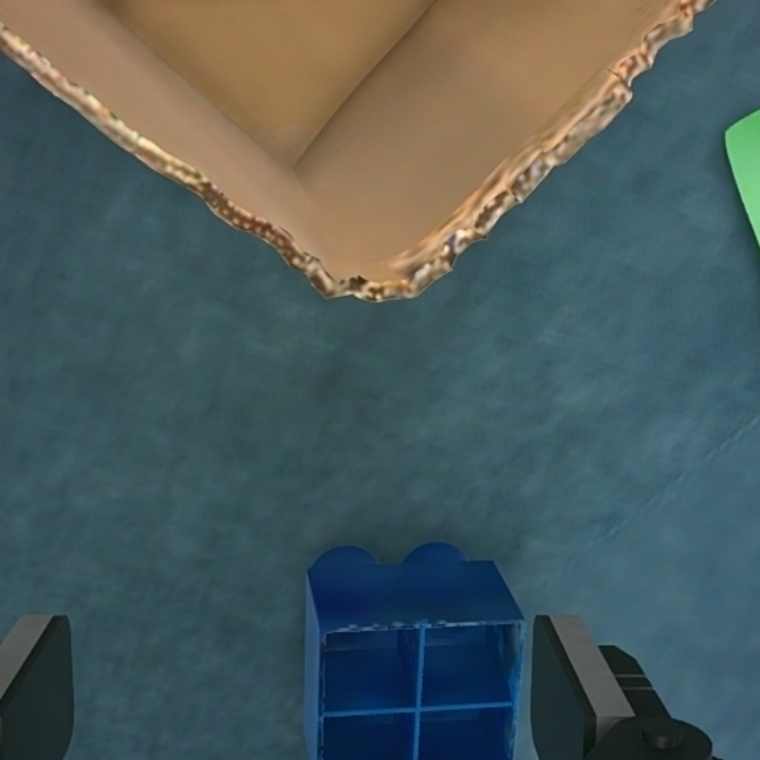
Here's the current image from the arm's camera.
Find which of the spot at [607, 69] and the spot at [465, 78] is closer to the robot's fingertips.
spot at [607, 69]

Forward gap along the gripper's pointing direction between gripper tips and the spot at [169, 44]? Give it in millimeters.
170

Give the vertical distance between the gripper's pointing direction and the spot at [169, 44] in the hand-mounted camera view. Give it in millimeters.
up by 114

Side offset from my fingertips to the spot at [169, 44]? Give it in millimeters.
left by 43

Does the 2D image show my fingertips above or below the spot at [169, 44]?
below

